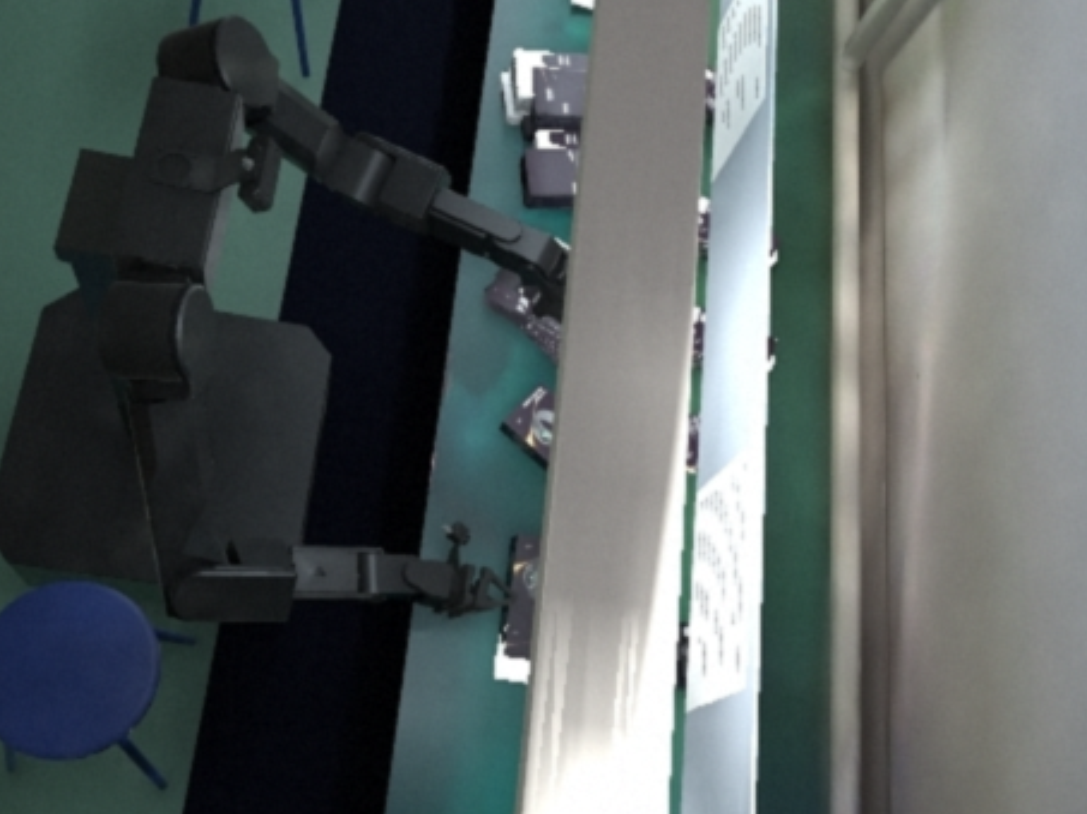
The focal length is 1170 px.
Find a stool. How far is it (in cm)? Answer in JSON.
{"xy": [104, 647], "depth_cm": 204.1}
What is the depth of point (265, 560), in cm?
161.9
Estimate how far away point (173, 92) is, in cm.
149.4
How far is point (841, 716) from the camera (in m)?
1.990
